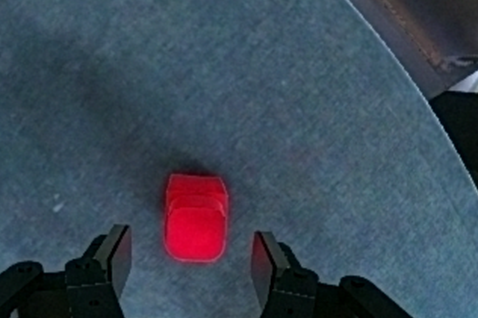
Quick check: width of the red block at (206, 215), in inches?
That'd be about 1.1 inches.
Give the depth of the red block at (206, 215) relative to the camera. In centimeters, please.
Its depth is about 16.9 centimeters.
